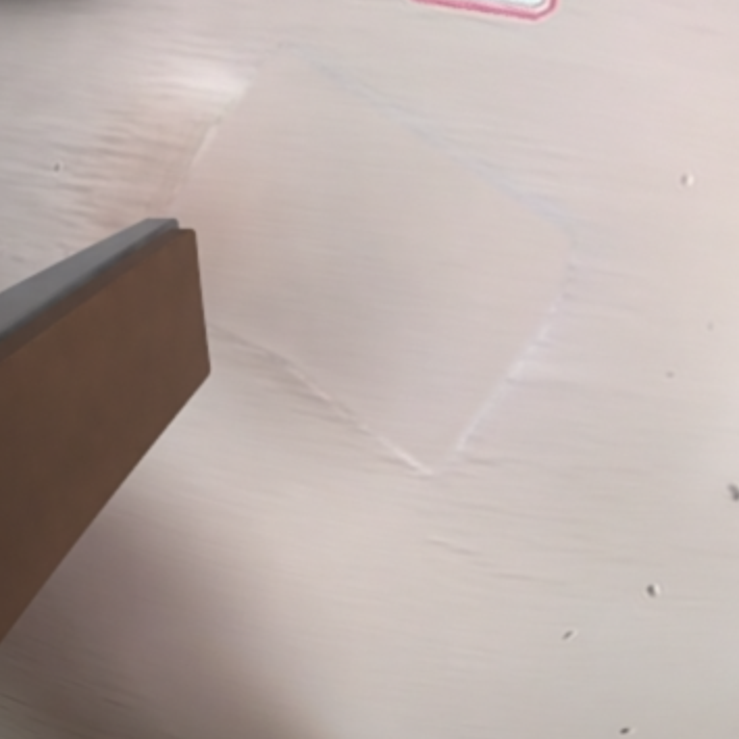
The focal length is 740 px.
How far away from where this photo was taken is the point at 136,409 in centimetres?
7.8

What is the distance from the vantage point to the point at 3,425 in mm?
55

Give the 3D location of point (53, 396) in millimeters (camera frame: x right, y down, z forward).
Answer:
(-28, 3, 62)

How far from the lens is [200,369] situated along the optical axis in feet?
0.311

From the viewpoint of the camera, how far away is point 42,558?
0.198 feet

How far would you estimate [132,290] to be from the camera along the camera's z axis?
75mm

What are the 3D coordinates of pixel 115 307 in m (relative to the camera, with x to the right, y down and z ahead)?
(-0.026, -0.006, 0.072)

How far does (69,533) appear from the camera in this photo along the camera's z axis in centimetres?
6.5

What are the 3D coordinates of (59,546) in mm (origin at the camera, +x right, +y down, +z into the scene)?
(-28, 17, 63)

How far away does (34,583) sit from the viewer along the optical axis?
5.9 centimetres

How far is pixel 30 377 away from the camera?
0.191 feet

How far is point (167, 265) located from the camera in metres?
0.083
